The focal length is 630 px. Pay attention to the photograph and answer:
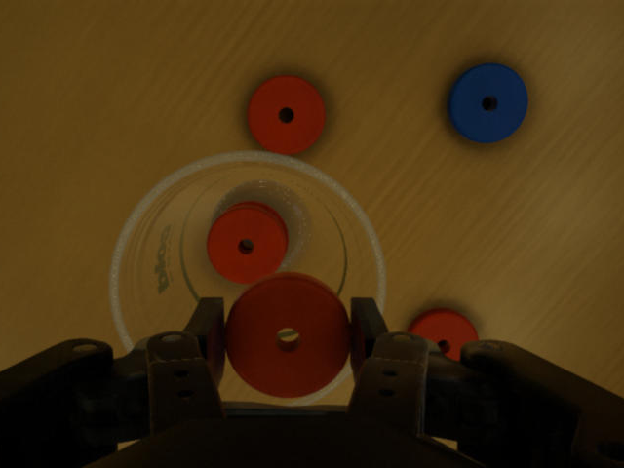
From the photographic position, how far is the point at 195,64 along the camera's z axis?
30.3 cm

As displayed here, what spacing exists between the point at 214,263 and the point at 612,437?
221 millimetres

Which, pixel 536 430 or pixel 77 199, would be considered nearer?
pixel 536 430

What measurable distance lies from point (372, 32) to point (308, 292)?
0.169m

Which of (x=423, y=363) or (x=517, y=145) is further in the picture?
(x=517, y=145)

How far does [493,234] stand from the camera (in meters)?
0.327

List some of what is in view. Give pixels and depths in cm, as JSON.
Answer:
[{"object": "blue disc", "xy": [486, 77], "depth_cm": 30.2}, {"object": "red-orange disc", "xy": [273, 90], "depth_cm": 29.8}]

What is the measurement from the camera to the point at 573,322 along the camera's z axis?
1.109 feet

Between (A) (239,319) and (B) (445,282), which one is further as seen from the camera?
(B) (445,282)

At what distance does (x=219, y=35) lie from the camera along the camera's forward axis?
0.987ft

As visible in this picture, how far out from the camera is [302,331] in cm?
18.5

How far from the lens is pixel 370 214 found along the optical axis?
0.321 meters

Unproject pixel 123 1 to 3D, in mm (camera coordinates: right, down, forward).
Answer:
(-90, -111, 296)

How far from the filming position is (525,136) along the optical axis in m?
0.317

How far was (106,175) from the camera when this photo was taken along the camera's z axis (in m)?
0.311

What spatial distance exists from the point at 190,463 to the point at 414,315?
0.954ft

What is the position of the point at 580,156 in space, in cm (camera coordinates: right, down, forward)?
(13.5, -3.9, 32.1)
